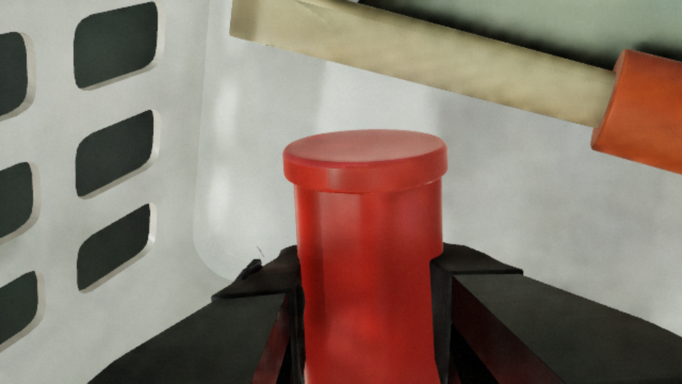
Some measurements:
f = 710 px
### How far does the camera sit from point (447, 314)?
It's about 0.122 m away.

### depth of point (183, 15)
I'd say 0.165 m.

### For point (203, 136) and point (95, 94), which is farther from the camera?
Point (203, 136) is the farther one.

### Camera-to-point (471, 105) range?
The camera is 0.164 m from point (471, 105).

